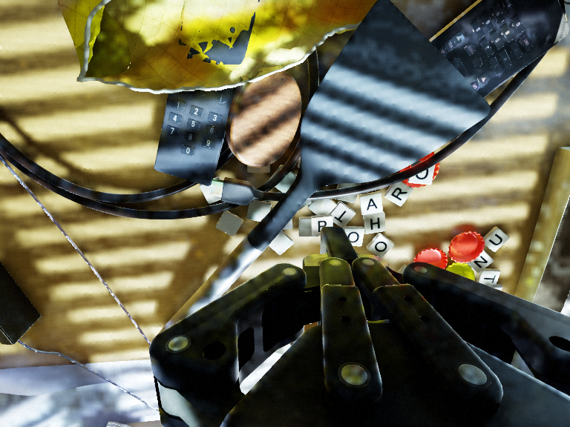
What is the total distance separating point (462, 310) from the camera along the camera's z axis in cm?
11.7

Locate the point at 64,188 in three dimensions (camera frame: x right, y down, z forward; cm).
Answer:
(-17.6, -2.0, 26.2)

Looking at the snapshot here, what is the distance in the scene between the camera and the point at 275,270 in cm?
11.9

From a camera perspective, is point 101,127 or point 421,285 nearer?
point 421,285

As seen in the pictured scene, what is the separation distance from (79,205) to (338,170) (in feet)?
0.73

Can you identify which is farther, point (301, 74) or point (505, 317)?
point (301, 74)

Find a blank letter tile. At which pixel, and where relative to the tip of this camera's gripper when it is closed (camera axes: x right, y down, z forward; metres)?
[306,223], offset (-0.004, -0.007, 0.119)

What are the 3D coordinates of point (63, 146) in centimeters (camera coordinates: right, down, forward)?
(-17.8, -5.4, 26.3)

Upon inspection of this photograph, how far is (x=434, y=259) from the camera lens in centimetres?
31.2

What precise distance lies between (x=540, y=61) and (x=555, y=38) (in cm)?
3.2

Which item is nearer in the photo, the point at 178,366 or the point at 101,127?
the point at 178,366

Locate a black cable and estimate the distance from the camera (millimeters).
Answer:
[228,188], 257 millimeters

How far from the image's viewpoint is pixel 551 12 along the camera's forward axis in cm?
21.3

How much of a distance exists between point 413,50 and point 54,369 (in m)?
0.45

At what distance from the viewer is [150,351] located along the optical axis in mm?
83

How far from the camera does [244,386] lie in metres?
0.36

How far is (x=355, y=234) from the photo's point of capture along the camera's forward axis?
29.6cm

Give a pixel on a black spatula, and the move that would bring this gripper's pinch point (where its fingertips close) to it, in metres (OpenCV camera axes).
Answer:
[391, 87], offset (0.044, -0.096, 0.035)

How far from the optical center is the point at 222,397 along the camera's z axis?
0.08 m
